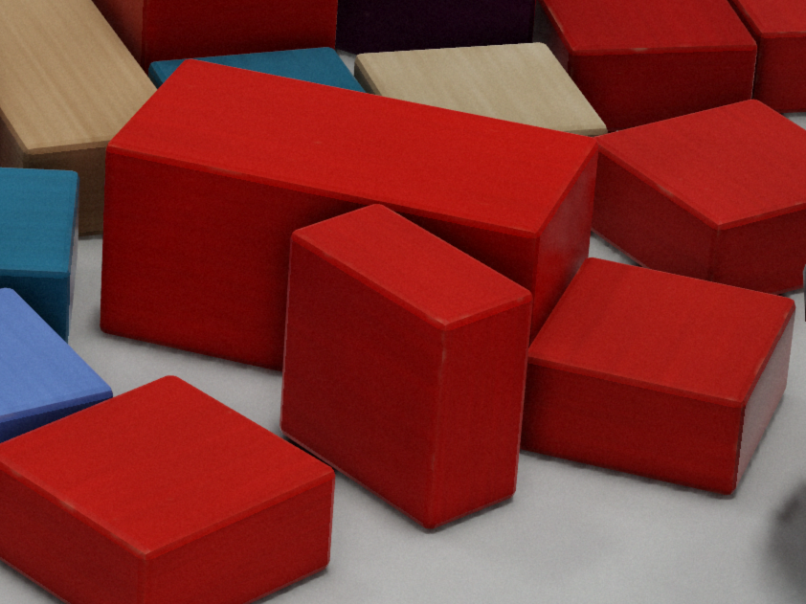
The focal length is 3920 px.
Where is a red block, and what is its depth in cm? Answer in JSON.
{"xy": [626, 377], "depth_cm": 48.2}
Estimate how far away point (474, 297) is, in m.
0.467
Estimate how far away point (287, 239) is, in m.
0.498
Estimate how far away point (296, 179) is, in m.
0.496
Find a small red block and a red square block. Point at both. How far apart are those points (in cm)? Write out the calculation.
Small red block: pixel (416, 378), depth ~ 46.7 cm
Red square block: pixel (221, 520), depth ~ 44.8 cm
Difference across the image ~ 2.8 cm
Depth difference = 46.7 - 44.8 = 1.9 cm
Total distance = sqrt(difference across the image**2 + depth difference**2) = sqrt(2.8**2 + 1.9**2) = 3.4 cm
